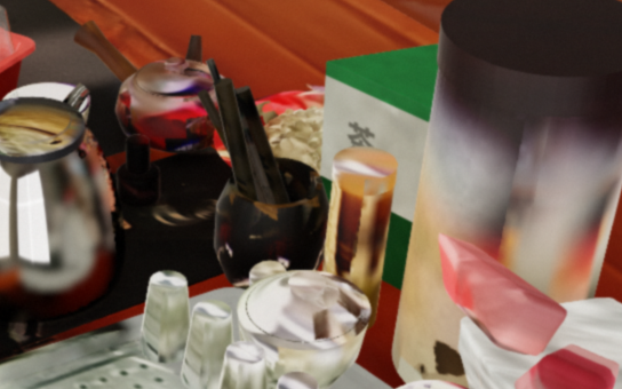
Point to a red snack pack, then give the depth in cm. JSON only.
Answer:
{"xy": [524, 331], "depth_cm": 100.8}

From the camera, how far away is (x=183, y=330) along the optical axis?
113.1 centimetres

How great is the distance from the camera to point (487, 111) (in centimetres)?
101.1

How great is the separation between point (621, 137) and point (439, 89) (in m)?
0.128

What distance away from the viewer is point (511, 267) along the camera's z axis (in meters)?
1.063

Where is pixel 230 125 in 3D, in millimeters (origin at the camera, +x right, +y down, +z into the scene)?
(-64, -55, 1201)

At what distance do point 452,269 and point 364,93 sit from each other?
213mm

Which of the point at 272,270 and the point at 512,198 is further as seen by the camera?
the point at 272,270

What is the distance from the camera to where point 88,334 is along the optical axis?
1.150m

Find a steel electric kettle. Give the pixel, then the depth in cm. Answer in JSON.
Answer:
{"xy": [63, 220], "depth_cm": 117.0}

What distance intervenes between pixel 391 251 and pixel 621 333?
266 mm

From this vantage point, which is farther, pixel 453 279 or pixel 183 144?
pixel 183 144

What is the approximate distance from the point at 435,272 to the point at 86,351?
27.1 cm

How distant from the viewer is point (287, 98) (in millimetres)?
1468

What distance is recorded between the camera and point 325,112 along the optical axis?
4.117ft

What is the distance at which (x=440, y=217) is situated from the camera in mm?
1077

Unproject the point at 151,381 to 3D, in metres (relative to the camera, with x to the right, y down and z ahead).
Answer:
(-0.119, 0.139, 1.118)

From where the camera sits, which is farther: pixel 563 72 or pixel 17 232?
pixel 17 232

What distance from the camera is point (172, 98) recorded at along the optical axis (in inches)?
55.77
